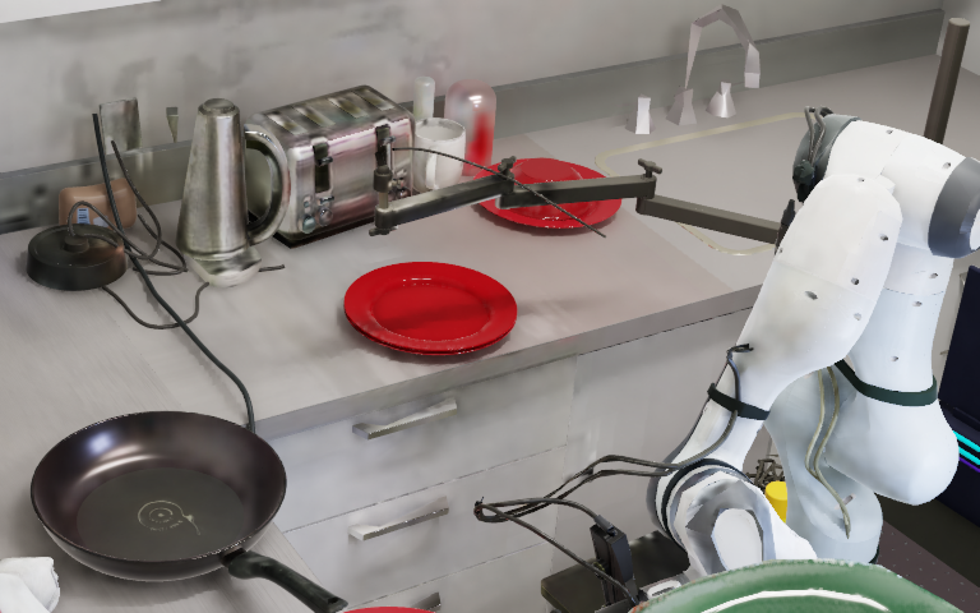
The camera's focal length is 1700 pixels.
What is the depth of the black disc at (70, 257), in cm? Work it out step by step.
Real size ≈ 14.8 cm
Edge pixels: (27, 257), (126, 257)
Size in pixels = 126 - 27 = 99 px
Distance = focal length · real size / size in pixels = 1700 · 14.8 / 99 = 254.1 cm
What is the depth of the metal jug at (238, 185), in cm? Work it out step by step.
Real size ≈ 25.7 cm
Edge pixels: (220, 287), (249, 124)
Size in pixels = √((249 - 220)² + (287 - 124)²) = 166 px
Distance = focal length · real size / size in pixels = 1700 · 25.7 / 166 = 263.2 cm
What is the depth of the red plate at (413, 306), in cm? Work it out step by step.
Real size ≈ 26.2 cm
Edge pixels: (344, 306), (516, 306)
Size in pixels = 516 - 344 = 172 px
Distance = focal length · real size / size in pixels = 1700 · 26.2 / 172 = 259.0 cm
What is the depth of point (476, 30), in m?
3.06
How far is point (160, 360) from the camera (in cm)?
243.9
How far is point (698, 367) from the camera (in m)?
2.82
